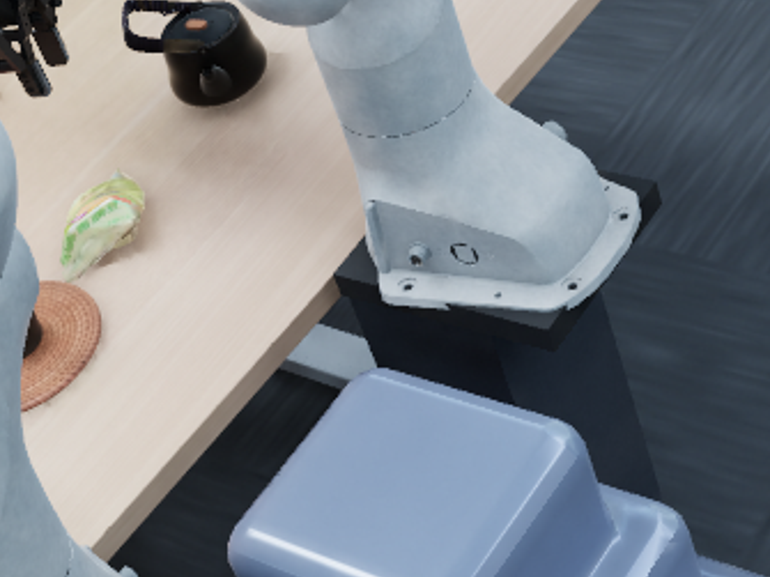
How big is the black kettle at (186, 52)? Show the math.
Physical span ≈ 12.4 cm
Opposite edges: (138, 51), (266, 55)
Span in pixels = √((266 − 138)² + (55 − 51)²) = 128 px
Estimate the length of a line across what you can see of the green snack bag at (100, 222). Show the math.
Physical span ≈ 8.8 cm
Opposite edges: (62, 250), (142, 192)
Span in pixels = √((142 − 62)² + (250 − 192)²) = 99 px
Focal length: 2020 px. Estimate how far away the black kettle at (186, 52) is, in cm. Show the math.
Depth = focal length × physical span ÷ span in pixels = 2020 × 12.4 ÷ 128 = 195.7 cm
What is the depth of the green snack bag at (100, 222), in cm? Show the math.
Depth = focal length × physical span ÷ span in pixels = 2020 × 8.8 ÷ 99 = 179.6 cm
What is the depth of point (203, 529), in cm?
248.2
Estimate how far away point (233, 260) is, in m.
1.72
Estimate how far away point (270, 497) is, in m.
1.48
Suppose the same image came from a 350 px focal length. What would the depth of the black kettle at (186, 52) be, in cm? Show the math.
Depth = focal length × physical span ÷ span in pixels = 350 × 12.4 ÷ 128 = 33.9 cm
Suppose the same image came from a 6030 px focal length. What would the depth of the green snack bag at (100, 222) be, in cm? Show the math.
Depth = focal length × physical span ÷ span in pixels = 6030 × 8.8 ÷ 99 = 536.0 cm
